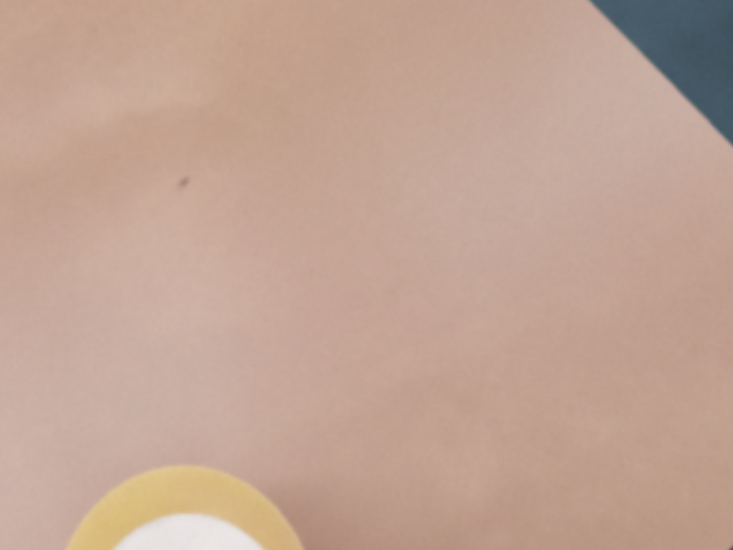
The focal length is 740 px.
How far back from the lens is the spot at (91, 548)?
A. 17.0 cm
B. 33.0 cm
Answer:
A
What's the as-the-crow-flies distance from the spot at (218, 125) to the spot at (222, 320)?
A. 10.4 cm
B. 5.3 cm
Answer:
A
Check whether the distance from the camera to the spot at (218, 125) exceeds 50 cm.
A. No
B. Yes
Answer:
A
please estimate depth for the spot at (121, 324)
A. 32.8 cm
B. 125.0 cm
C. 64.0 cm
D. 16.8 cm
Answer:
A
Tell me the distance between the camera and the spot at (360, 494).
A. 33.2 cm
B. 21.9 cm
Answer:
A
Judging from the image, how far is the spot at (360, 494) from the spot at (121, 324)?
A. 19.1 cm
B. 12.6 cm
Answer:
B
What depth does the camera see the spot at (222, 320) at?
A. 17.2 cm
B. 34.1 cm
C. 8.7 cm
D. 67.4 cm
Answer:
B
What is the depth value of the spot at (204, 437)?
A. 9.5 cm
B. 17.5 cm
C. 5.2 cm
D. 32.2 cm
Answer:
D
